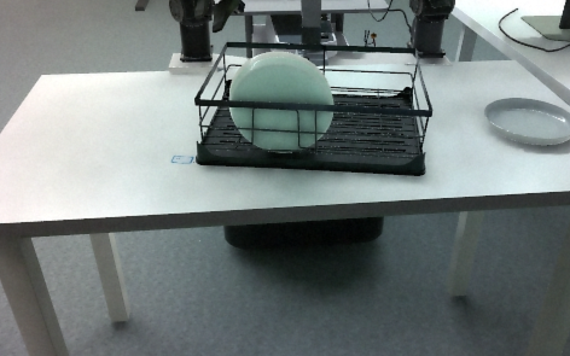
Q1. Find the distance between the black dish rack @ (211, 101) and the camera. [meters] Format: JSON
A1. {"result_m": 0.948}

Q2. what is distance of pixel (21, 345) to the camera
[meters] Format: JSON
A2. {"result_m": 1.630}

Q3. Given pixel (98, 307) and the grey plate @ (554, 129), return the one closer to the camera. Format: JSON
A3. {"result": "grey plate @ (554, 129)"}

